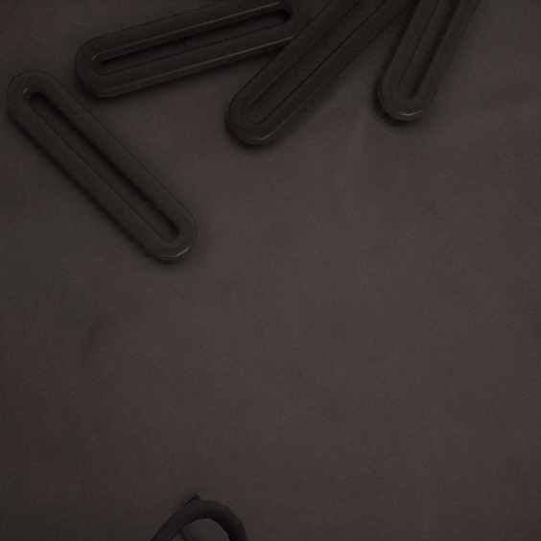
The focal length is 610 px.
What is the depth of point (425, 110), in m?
0.152
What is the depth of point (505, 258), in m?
0.157
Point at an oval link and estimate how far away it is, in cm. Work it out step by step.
Position in the image: (113, 152)
Edge pixels: (13, 77), (190, 252)
Apparent span = √((190 − 13)² + (252 − 77)²) = 249 px
Actual span ≈ 6.0 cm
Distance from the camera = focal length × actual span / apparent span = 610 × 6.0 / 249 = 14.7 cm
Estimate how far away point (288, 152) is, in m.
0.155
